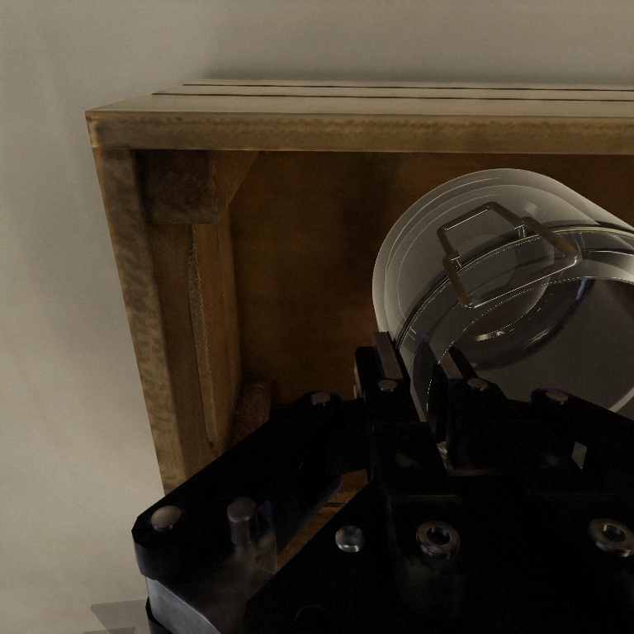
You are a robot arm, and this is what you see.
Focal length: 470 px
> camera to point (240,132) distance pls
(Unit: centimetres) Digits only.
12.3
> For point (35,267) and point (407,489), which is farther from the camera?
point (35,267)
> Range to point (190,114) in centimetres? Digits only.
12.1
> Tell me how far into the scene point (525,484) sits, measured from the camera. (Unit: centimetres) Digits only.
8.4
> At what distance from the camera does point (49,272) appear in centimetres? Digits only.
29.6
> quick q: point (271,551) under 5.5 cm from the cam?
no
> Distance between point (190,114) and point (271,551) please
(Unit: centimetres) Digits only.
10.5
